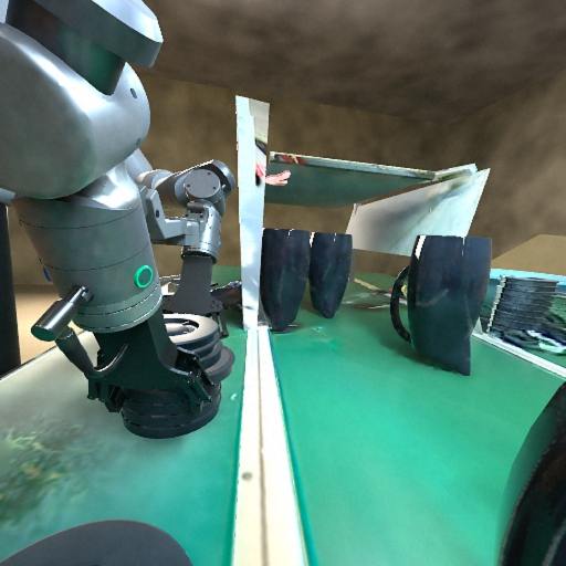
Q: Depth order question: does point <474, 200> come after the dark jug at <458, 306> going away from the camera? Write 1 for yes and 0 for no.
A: 1
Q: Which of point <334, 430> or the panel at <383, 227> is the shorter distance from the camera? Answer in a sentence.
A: Of the two, point <334, 430> and the panel at <383, 227>, the one nearest the camera is point <334, 430>.
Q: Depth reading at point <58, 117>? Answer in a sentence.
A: The z-distance from the camera to point <58, 117> is 100 mm.
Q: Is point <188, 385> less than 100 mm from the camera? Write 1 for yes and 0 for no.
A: 0
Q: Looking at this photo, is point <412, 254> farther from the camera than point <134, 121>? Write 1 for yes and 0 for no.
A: 1
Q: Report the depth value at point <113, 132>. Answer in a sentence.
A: As far as I can tell, point <113, 132> is 121 mm from the camera.
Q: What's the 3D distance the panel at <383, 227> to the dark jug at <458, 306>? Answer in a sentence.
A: As the crow flies, the panel at <383, 227> to the dark jug at <458, 306> is 660 mm.
